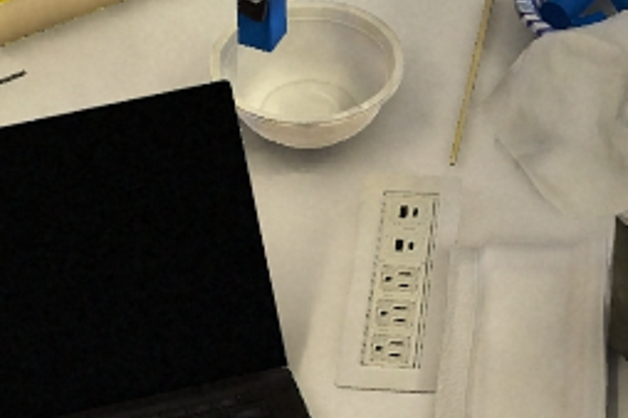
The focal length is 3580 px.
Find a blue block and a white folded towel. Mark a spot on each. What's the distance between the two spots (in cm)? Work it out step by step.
Blue block: pixel (268, 38), depth ~ 283.9 cm
White folded towel: pixel (525, 302), depth ~ 268.8 cm
Gap across the image ~ 26.9 cm
Depth gap = 283.9 - 268.8 = 15.1 cm
Total distance = sqrt(gap across the image**2 + depth gap**2) = sqrt(26.9**2 + 15.1**2) = 30.8 cm
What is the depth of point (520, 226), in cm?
277.5
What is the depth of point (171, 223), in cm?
264.6
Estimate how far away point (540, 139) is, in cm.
284.6
